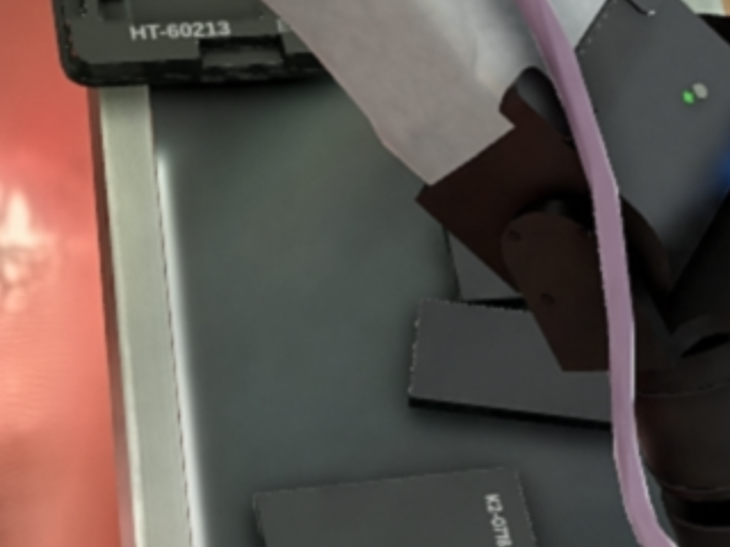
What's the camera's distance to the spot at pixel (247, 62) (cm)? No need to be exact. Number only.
127
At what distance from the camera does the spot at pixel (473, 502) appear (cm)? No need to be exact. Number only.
115
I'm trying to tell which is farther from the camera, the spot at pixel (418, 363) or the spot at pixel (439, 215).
spot at pixel (418, 363)
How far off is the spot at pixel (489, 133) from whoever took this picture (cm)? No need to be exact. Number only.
89
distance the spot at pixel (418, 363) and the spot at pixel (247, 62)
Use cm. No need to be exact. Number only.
15
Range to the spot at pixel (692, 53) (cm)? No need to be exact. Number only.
92
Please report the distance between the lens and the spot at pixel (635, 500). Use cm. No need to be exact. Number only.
84
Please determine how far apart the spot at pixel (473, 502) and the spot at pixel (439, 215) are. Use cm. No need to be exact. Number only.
25
